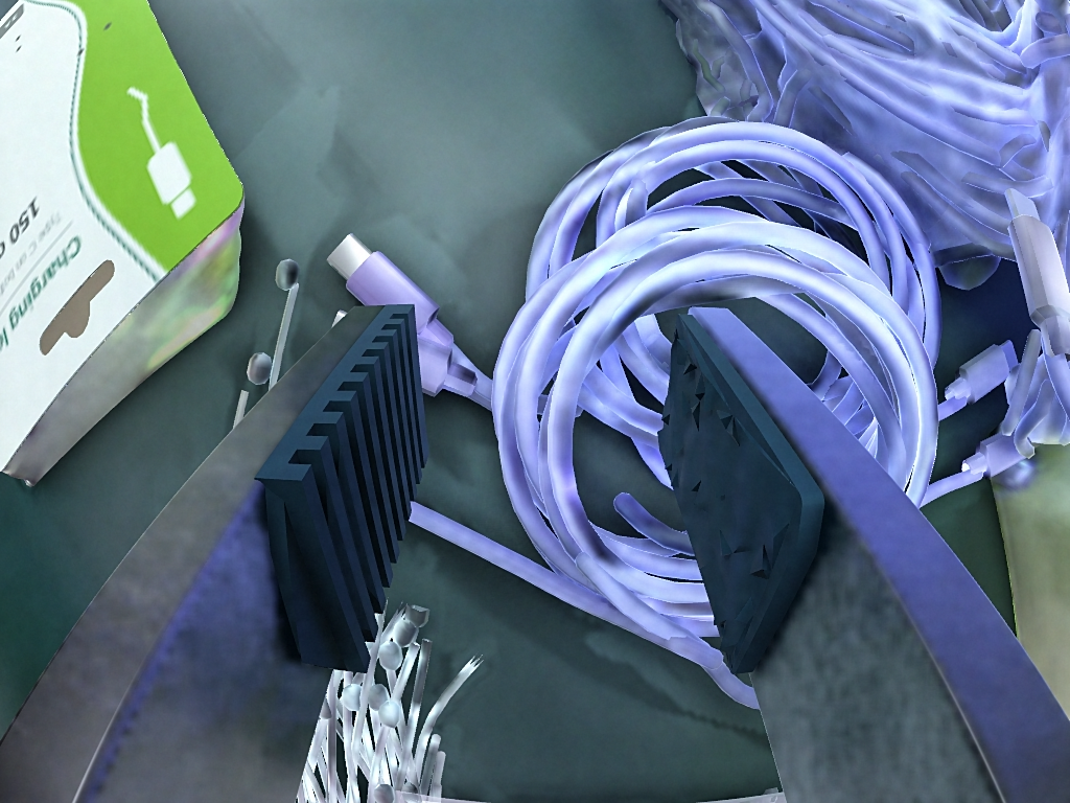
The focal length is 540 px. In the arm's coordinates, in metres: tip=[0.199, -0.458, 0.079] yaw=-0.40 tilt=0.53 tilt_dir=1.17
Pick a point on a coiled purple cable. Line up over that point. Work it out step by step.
Coiled purple cable: at (728, 242)
Spot straight below the gripper: (539, 394)
Offset right in the image: about 0.032 m
Offset up in the image: about 0.025 m
Image right, in the arm's axes = (cos(yaw), sin(yaw)) = (cos(-0.40), sin(-0.40)) = (0.921, -0.389)
Image up, in the arm's axes = (-sin(yaw), cos(yaw)) = (0.389, 0.921)
Move = offset right * image right + offset up * image up = 0.032 * (0.921, -0.389) + 0.025 * (0.389, 0.921) = (0.039, 0.011) m
New position = tip + move = (0.199, -0.458) + (0.039, 0.011) = (0.238, -0.447) m
Length of the move = sqrt(0.039^2 + 0.011^2) = 0.041 m
Lined up to begin with (within 0.02 m)? 0.041 >= 0.02, so no
